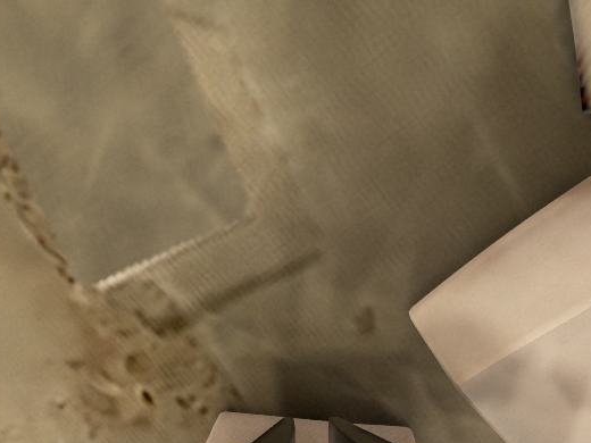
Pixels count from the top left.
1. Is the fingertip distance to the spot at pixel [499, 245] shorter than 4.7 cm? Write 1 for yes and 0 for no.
0
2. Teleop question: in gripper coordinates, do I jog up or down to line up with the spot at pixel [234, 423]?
It's down.
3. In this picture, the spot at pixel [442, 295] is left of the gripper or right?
Hmm, right.
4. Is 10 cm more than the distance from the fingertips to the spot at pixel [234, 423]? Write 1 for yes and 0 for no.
1
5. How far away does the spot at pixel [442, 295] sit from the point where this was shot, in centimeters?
13.0 cm, roughly.
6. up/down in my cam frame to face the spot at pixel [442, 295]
Up, toward the spot at pixel [442, 295].
